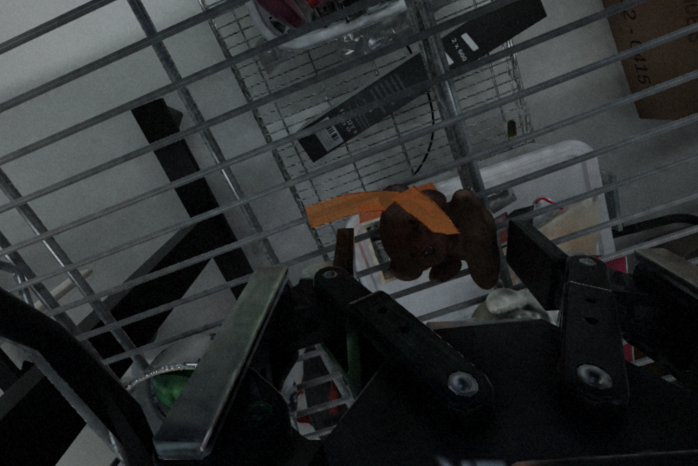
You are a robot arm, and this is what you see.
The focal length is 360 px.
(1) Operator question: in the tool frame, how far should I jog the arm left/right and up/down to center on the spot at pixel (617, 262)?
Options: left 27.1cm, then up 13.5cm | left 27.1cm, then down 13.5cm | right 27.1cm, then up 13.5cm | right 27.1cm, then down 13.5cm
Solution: right 27.1cm, then down 13.5cm
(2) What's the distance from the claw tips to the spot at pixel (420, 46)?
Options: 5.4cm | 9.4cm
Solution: 9.4cm
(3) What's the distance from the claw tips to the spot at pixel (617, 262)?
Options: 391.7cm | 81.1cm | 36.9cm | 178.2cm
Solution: 36.9cm
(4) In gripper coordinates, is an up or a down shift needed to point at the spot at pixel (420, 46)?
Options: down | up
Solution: up
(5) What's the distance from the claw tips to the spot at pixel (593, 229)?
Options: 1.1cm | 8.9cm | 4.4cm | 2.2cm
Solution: 8.9cm
